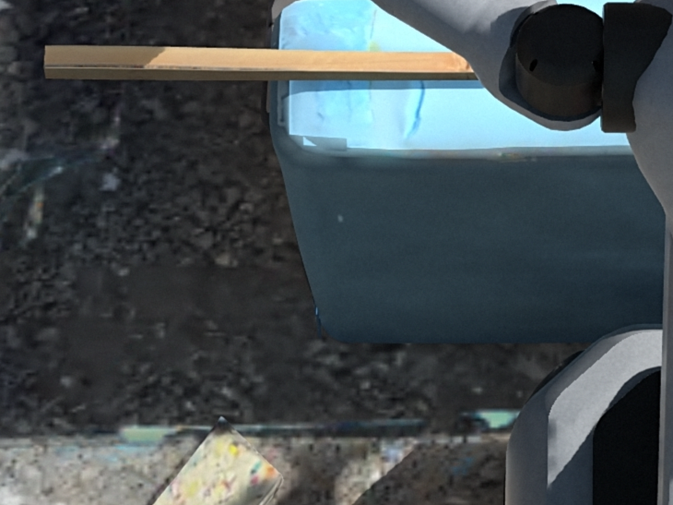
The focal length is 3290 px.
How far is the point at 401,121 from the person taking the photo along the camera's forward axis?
397.5 cm

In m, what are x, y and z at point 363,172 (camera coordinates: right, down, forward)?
(0.033, -0.098, 4.036)

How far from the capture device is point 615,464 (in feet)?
13.738

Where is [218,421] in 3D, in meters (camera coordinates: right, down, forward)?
(-0.163, 0.234, 4.547)

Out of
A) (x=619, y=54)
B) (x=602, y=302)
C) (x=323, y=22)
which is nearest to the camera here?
(x=619, y=54)

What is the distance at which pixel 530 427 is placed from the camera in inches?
167.63

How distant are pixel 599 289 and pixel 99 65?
2.673 ft

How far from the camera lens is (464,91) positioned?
3973 mm

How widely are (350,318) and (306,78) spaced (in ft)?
2.055

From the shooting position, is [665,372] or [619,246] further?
[619,246]

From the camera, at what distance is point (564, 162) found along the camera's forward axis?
157.60 inches

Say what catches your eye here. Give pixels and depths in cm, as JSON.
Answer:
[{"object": "long wooden plank", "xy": [228, 68], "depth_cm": 396.2}]

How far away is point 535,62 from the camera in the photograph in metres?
3.370

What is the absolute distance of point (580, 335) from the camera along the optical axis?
14.970 feet

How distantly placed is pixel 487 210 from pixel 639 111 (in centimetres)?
82.2

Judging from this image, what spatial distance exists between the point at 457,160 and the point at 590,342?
2.197ft

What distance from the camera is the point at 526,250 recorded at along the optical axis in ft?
14.062

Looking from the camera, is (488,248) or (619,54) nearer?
(619,54)
